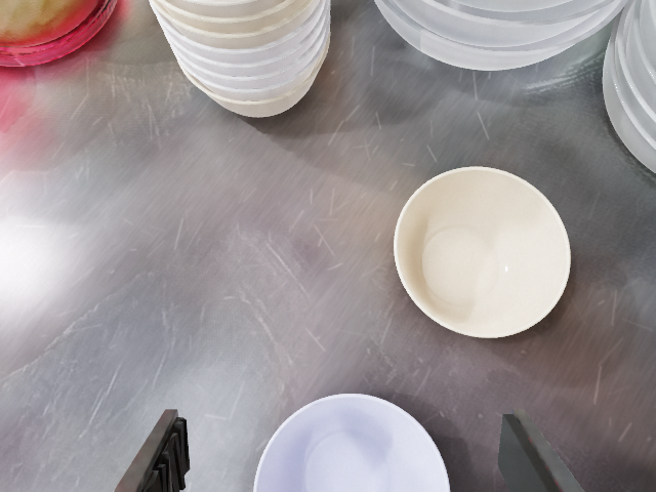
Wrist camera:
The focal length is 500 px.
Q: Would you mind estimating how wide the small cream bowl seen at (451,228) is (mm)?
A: 92 mm
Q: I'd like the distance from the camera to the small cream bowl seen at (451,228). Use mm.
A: 309 mm
